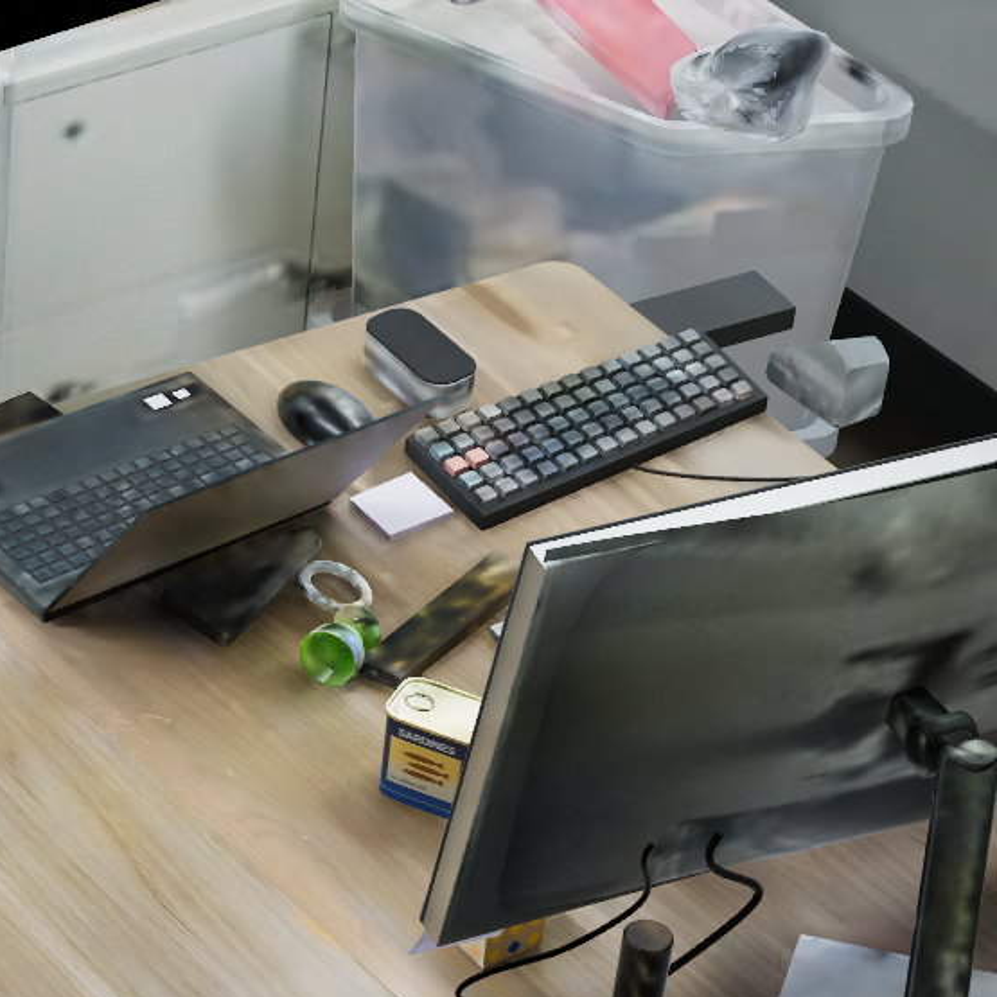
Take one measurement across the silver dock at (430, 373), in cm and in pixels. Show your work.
True span ~ 12.0 cm
Opposite edges: (368, 320), (468, 406)
Span in pixels = sqrt((468 - 368)**2 + (406 - 320)**2) = 132 px
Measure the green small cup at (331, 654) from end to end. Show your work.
True span ~ 7.1 cm
Opposite edges: (310, 676), (372, 614)
Span in pixels = sqrt((372 - 310)**2 + (676 - 614)**2) = 88 px
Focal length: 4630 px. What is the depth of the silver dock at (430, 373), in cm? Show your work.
Distance from the camera = focal length * true span / span in pixels = 4630 * 12.0 / 132 = 420.9 cm
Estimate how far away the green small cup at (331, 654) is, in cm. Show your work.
Distance from the camera = focal length * true span / span in pixels = 4630 * 7.1 / 88 = 373.6 cm
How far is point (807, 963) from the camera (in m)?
3.453
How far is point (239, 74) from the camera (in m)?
4.876
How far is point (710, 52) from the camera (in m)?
4.466
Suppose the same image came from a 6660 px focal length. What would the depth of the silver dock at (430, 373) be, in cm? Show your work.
Distance from the camera = focal length * true span / span in pixels = 6660 * 12.0 / 132 = 605.5 cm
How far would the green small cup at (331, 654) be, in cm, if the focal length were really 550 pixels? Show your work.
Distance from the camera = focal length * true span / span in pixels = 550 * 7.1 / 88 = 44.4 cm
